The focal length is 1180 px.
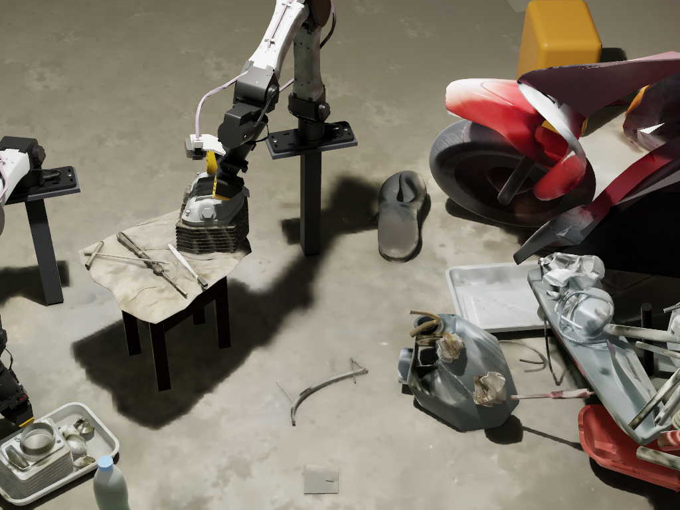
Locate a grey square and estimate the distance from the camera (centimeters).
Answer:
[315, 475], 255.0 centimeters

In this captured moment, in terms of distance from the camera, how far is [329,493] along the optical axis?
2519 millimetres

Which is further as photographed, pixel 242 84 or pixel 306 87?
pixel 306 87

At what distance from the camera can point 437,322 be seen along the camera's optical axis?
8.513ft

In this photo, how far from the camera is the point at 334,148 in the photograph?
280.7 centimetres

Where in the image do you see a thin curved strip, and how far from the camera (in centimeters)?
[336, 377], 274.2 centimeters

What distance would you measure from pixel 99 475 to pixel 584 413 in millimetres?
1061

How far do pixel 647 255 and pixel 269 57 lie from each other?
971 mm

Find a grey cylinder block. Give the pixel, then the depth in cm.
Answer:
[42,459], 247.6 cm

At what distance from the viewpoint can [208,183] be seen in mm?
2549

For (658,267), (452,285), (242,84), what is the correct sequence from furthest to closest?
(452,285) → (658,267) → (242,84)

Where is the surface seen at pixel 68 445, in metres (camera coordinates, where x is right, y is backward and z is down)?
(-0.580, -2.509, 0.407)

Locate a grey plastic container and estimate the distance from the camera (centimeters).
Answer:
(475,375), 260.3 centimeters

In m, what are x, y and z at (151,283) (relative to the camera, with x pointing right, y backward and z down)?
(-0.402, -2.504, 0.062)

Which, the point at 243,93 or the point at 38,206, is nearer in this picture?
the point at 243,93

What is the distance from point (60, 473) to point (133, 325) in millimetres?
389

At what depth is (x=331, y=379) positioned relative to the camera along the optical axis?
8.981 feet

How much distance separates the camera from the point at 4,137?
2.567m

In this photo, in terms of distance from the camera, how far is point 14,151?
2.530 m

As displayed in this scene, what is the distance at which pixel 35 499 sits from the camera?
2.485m

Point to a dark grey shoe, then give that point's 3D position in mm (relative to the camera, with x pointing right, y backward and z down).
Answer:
[402,203], at (163, -3083, -135)

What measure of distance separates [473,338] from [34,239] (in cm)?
104.5
